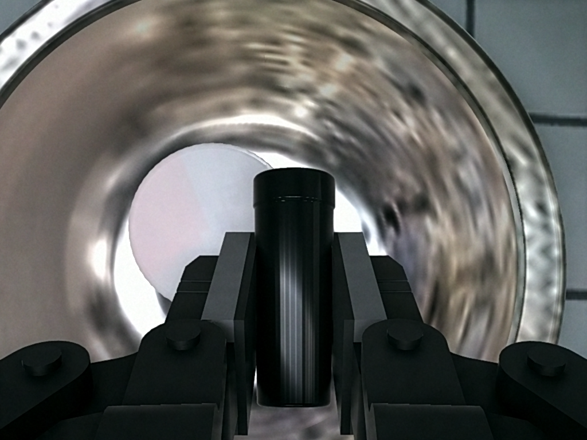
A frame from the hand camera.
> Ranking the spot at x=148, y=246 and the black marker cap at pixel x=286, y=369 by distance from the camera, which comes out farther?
The spot at x=148, y=246
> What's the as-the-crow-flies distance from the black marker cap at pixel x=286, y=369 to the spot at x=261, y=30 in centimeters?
8.1 centimetres
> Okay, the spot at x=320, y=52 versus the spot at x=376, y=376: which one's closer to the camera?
The spot at x=376, y=376
